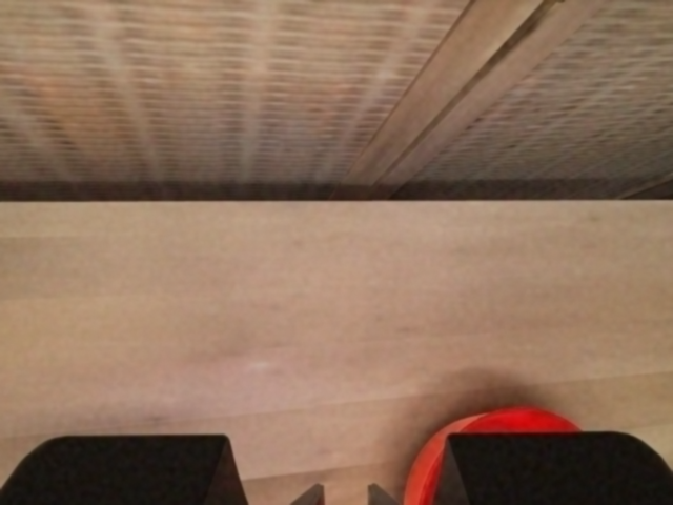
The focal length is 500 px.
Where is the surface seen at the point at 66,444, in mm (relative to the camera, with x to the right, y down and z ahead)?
(-26, 19, 49)

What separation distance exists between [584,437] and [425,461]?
0.235m

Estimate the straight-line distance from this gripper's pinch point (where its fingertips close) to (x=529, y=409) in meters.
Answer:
0.147

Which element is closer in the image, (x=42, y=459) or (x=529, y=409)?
(x=42, y=459)

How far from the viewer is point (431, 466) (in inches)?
9.66

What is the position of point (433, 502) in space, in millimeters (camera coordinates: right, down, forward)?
(11, 28, 57)

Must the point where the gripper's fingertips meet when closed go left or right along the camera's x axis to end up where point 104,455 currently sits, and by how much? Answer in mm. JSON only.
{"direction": "left", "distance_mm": 25}

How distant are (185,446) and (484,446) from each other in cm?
2.8

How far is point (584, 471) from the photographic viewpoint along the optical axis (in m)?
0.044

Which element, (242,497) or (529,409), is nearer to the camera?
(242,497)

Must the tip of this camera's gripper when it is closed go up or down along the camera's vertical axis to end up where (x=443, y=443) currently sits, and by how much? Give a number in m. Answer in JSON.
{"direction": "down", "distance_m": 0.025}

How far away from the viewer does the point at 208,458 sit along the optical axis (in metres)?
0.047

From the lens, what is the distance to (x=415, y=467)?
0.900ft

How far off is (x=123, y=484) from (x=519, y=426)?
293 millimetres

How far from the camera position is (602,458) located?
0.046m

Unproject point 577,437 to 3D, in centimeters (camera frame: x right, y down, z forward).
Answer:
(2.3, 1.8, 4.8)

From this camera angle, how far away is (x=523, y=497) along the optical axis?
0.042 meters

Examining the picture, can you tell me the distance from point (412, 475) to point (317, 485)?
0.149 meters

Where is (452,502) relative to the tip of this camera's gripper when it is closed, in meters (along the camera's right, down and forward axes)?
(0.008, -0.049, -0.103)

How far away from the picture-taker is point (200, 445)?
0.158ft

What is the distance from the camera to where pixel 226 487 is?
0.049m

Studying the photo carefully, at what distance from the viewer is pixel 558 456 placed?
4.6 centimetres

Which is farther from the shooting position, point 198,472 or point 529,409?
point 529,409

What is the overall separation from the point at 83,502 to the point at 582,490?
0.043m
